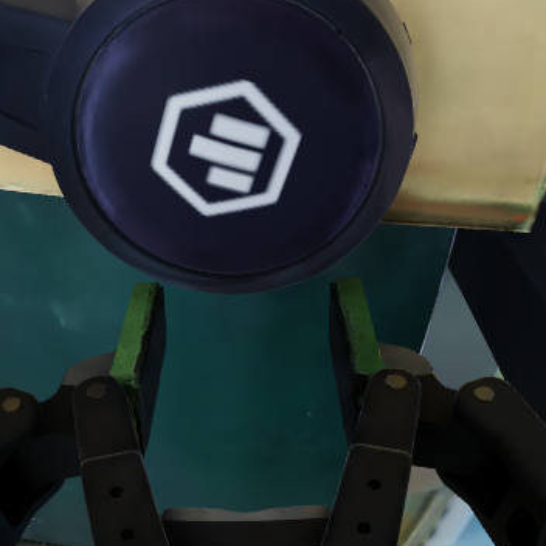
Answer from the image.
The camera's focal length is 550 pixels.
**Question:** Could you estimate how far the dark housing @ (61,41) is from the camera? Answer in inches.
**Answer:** Around 4.0 inches

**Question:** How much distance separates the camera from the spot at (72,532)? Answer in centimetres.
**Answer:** Around 44.8 centimetres

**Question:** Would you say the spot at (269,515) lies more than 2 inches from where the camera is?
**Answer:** Yes

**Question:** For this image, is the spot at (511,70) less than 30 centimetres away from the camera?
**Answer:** Yes

